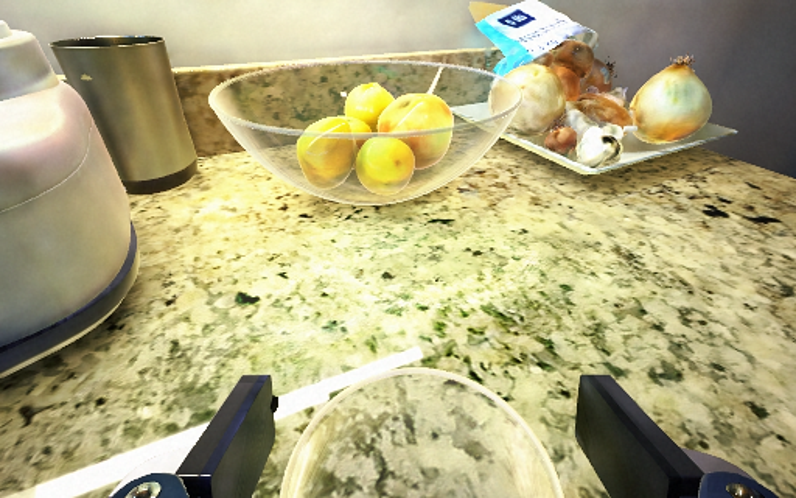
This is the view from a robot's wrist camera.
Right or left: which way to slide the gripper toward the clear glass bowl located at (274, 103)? That's left.
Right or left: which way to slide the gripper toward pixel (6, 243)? That's left.
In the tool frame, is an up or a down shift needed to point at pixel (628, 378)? Go down.
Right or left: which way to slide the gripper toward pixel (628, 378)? That's right.
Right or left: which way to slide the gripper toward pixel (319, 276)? That's left.
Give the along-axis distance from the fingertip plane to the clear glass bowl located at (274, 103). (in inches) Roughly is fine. Looks like 14 in.
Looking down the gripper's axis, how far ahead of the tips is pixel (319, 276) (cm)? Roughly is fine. Something like 18 cm.
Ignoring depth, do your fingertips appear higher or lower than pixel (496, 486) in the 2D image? In the 2D image, the fingertips appear higher than pixel (496, 486).
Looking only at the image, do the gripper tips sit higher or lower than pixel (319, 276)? In the image, the gripper tips appear lower than pixel (319, 276).
